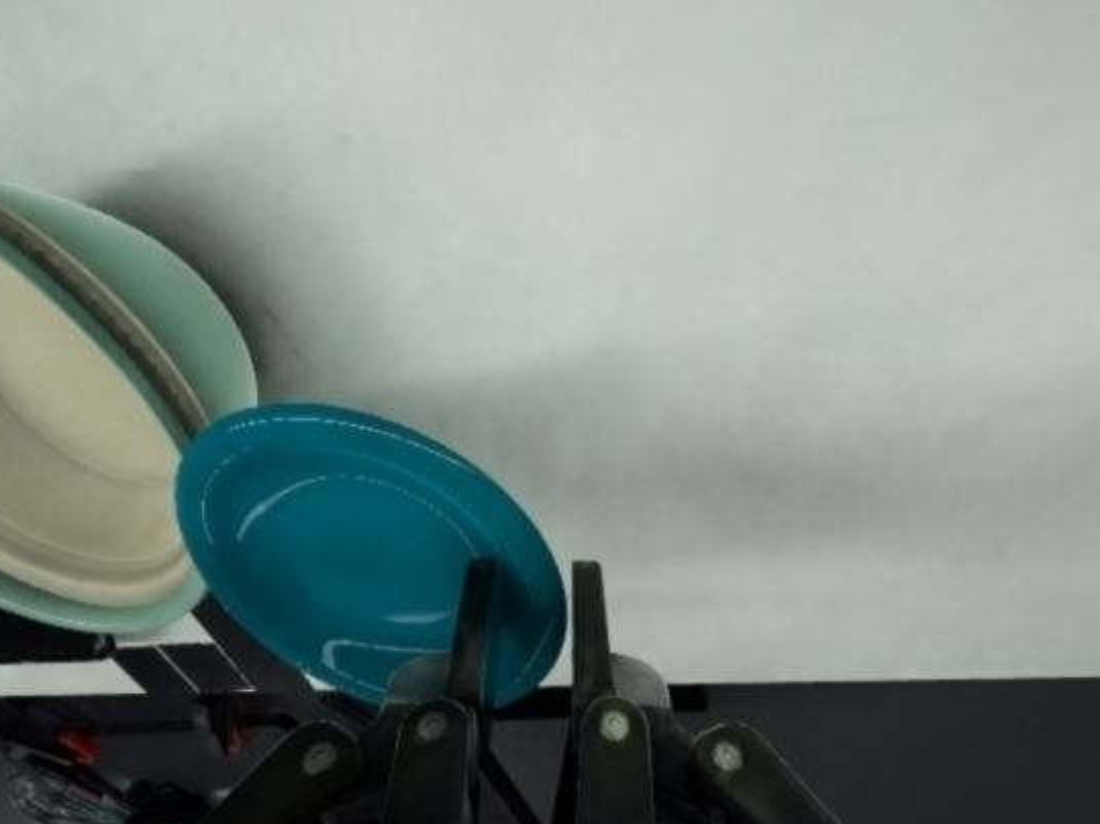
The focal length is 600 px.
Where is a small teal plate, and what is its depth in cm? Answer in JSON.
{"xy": [362, 578], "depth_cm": 15.8}
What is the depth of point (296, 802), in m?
0.093
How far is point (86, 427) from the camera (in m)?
0.227
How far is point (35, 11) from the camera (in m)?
0.186
